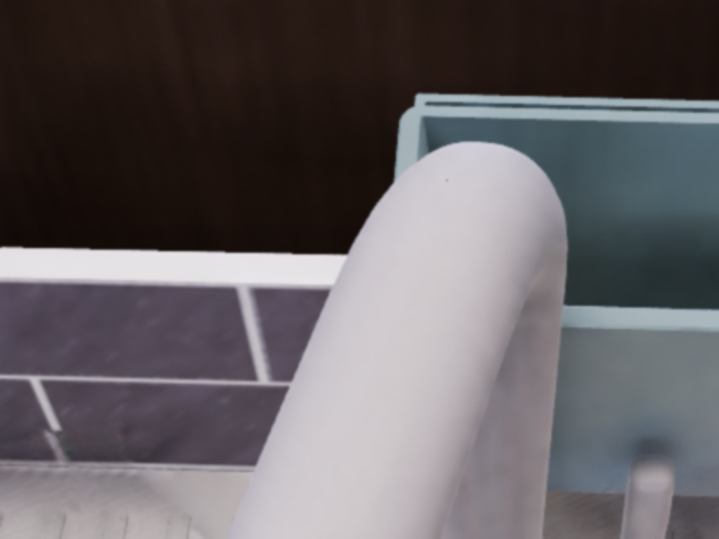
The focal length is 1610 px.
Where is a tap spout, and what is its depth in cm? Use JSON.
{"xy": [407, 332], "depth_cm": 20.7}
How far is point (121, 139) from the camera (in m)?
0.577
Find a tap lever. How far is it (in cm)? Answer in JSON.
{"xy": [654, 507], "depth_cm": 36.5}
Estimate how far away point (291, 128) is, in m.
0.569
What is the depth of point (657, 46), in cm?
52.7
